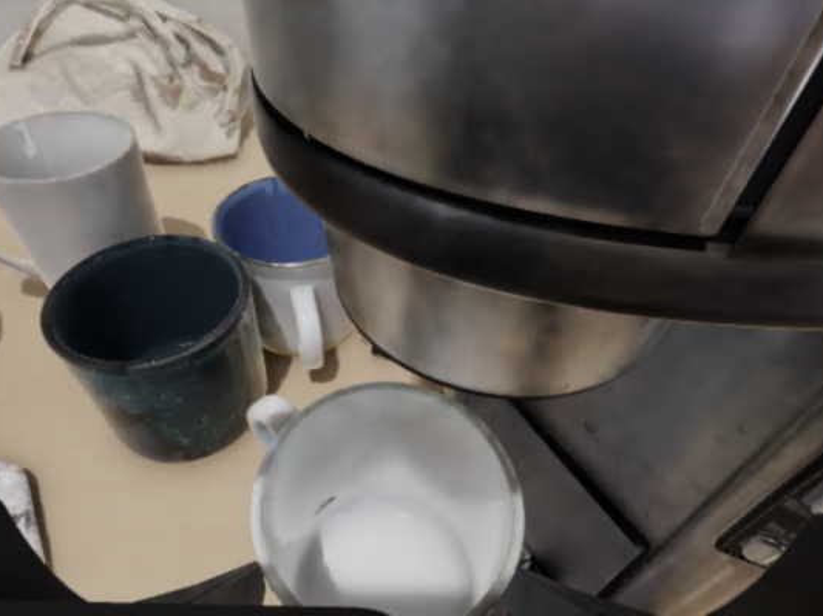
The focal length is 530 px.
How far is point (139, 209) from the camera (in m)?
0.337
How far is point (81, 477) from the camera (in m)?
0.299
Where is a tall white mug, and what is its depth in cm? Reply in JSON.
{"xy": [101, 199], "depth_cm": 30.9}
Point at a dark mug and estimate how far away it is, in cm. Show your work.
Pixel: (125, 349)
Endpoints: (105, 248), (242, 436)
Size in pixels = sqrt((242 - 105)^2 + (436 - 248)^2) = 233 px
Physical size ≈ 13.3 cm
Depth = focal length * physical size / size in pixels = 530 * 13.3 / 233 = 30.3 cm
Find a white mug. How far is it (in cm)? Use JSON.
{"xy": [414, 542], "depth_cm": 21.6}
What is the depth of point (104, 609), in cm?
3.9
